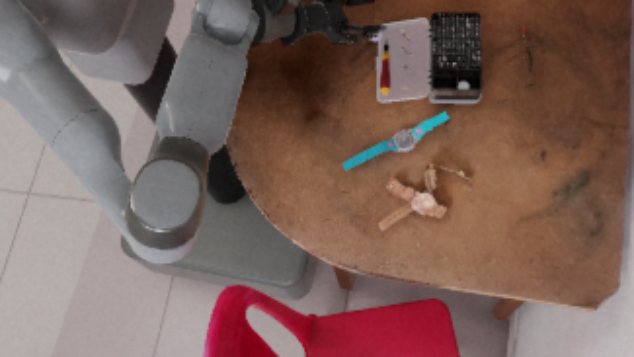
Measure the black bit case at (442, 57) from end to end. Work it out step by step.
Actual size ≈ 19.7 cm
Endpoints: (376, 57), (481, 57)
Size in pixels = 481 - 376 = 105 px
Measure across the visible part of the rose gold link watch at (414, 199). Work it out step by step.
Actual size ≈ 11.1 cm
Endpoints: (387, 185), (444, 214)
Size in pixels = sqrt((444 - 387)^2 + (214 - 185)^2) = 64 px
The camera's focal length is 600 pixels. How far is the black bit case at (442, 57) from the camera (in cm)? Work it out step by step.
Distance = focal length * actual size / size in pixels = 600 * 19.7 / 105 = 112.6 cm
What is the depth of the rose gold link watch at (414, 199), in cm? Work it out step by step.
Distance = focal length * actual size / size in pixels = 600 * 11.1 / 64 = 104.1 cm
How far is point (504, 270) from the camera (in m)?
1.008
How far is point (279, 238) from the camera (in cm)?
180.8
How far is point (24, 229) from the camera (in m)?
2.137
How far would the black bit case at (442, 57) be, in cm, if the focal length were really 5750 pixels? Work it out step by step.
Distance = focal length * actual size / size in pixels = 5750 * 19.7 / 105 = 1078.8 cm
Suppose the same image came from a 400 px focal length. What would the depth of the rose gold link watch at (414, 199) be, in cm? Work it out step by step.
Distance = focal length * actual size / size in pixels = 400 * 11.1 / 64 = 69.4 cm
